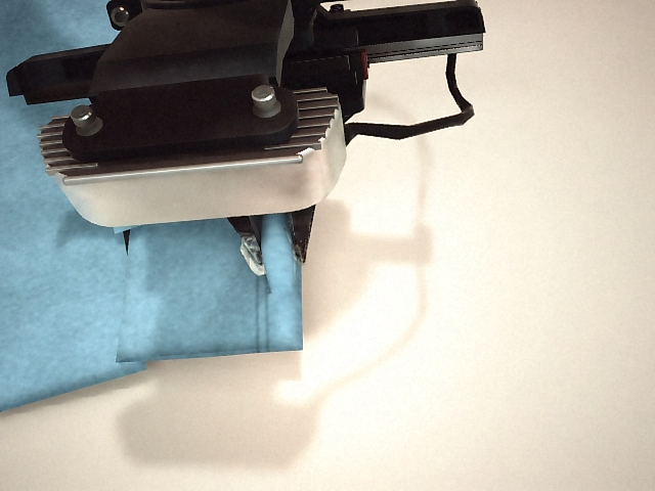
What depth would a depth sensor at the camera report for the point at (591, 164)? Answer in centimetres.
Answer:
36.6 cm.
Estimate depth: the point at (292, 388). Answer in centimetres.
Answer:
30.8 cm.
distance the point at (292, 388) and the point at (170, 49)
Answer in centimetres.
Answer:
17.0 cm.
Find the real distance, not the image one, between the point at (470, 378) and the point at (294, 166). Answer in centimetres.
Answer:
18.0 cm.
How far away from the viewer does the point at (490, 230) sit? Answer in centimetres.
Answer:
34.6 cm.
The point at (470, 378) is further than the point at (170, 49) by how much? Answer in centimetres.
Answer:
12.4 cm.
